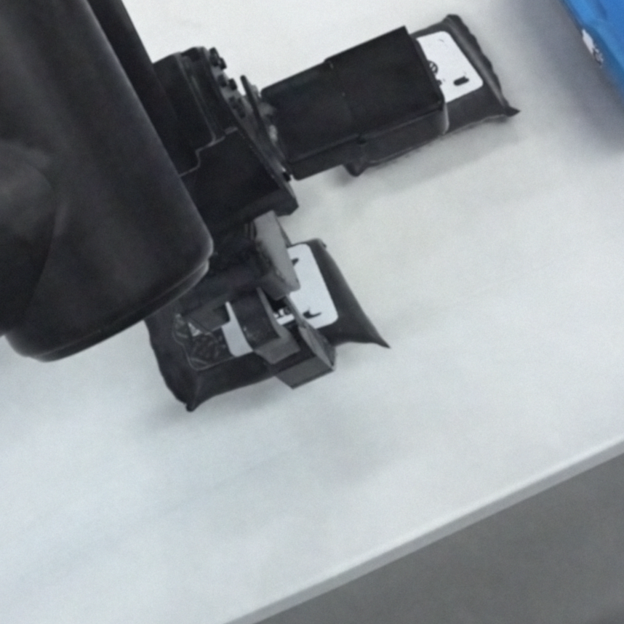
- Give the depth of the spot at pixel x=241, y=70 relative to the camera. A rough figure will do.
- about 82 centimetres
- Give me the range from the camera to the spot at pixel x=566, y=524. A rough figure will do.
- about 144 centimetres
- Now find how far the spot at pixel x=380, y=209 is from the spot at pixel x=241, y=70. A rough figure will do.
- about 15 centimetres
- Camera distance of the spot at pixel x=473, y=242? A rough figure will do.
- about 76 centimetres
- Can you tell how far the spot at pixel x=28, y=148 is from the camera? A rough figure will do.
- about 34 centimetres
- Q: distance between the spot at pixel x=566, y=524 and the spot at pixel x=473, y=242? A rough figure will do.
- about 78 centimetres
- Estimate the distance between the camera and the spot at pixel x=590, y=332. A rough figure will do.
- about 73 centimetres
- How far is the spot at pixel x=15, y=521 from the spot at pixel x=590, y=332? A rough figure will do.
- about 37 centimetres
